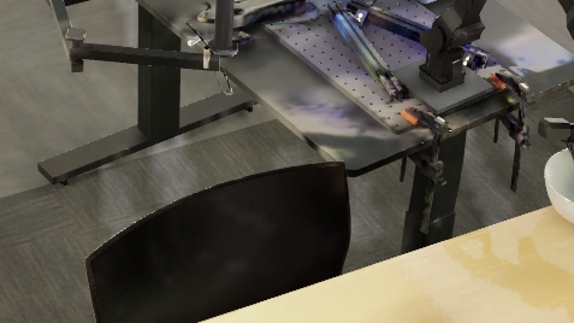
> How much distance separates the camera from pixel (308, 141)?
The depth of pixel (308, 141) is 3.43 m.
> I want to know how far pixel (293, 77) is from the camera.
Looking through the camera, pixel (293, 77) is about 3.57 m away.
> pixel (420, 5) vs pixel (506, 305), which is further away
In this photo, of pixel (420, 5) and pixel (506, 305), the more distant one is pixel (420, 5).
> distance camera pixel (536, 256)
The camera is separated from pixel (536, 256) by 3.10 m.
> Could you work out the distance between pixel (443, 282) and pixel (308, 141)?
From pixel (443, 282) to pixel (308, 141) it is 0.50 m.
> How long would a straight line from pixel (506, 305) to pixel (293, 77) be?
Pixel (293, 77) lies at a distance from pixel (506, 305) of about 0.76 m.
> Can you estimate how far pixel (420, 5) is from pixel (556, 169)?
Pixel (556, 169) and pixel (420, 5) sit about 0.67 m from each other.
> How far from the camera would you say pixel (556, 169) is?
Looking through the camera, pixel (556, 169) is about 3.21 m away.
